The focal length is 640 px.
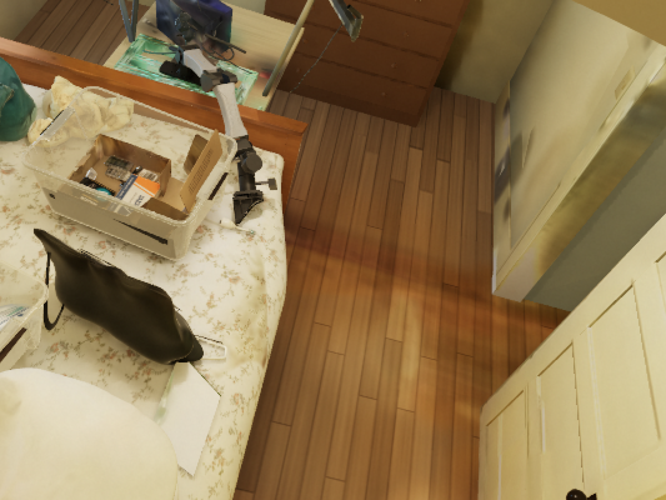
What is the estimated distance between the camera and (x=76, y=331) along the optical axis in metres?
1.822

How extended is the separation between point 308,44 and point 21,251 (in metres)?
2.076

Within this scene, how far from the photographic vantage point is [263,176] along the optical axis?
91.54 inches

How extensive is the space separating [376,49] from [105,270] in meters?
2.294

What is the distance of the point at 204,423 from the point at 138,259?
583 millimetres

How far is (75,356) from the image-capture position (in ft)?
5.823

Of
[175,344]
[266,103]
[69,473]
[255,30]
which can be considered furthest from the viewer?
[255,30]

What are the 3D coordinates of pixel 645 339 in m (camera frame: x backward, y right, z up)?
(-1.715, 0.823, -0.235)

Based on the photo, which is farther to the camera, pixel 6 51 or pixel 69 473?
pixel 6 51

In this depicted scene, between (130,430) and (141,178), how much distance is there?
3.149ft

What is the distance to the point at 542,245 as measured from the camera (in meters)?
2.841

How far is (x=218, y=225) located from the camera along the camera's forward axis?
7.059ft

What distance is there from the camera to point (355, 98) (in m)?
3.694

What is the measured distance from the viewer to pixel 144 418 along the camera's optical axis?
5.041 ft

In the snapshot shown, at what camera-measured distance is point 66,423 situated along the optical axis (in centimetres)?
142.6

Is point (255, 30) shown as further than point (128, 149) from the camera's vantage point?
Yes

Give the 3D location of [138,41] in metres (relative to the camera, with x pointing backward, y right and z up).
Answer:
(-2.537, -0.781, 0.834)

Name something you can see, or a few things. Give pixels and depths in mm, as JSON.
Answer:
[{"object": "clear container", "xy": [136, 118], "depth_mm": 2085}, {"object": "brown cardboard box", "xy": [204, 153], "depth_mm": 1883}, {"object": "black tote bag", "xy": [156, 336], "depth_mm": 1671}, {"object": "flat white slab", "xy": [195, 404], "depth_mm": 1753}]
